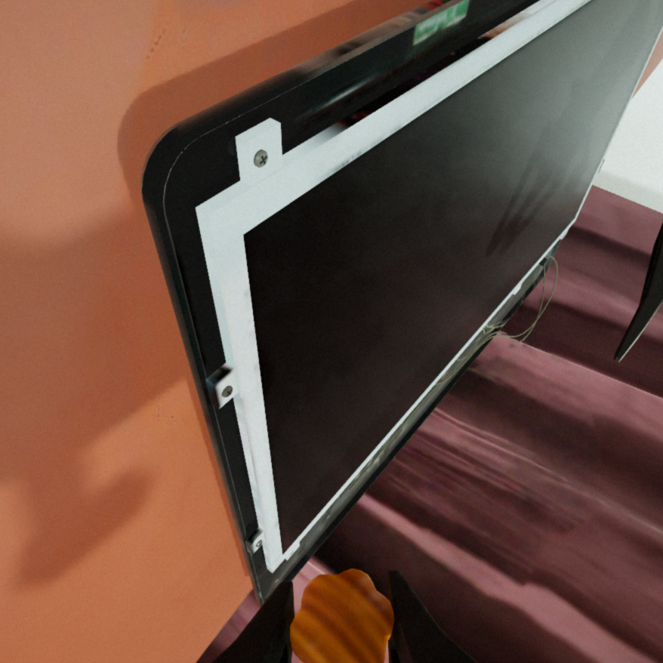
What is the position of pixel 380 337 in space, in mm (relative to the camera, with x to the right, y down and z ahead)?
(25, 3, 278)

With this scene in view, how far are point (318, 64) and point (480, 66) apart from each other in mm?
91

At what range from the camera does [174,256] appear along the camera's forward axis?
14.0 centimetres

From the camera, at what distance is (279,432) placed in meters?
0.23

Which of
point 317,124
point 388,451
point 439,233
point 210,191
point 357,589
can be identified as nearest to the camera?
point 357,589

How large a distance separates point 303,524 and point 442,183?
21.9 cm

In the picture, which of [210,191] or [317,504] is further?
[317,504]

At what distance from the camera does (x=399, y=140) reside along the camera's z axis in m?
0.19

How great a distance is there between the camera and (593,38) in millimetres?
306

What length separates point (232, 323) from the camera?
0.17 m

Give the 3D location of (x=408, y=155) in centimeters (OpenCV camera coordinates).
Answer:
(2.8, -6.3, 20.1)

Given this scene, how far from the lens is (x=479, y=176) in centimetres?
27.2

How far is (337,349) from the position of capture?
0.787 ft

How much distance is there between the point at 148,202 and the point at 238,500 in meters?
0.17

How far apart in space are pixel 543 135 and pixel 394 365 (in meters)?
0.16

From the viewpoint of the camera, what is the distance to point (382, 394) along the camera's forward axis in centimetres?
33.2
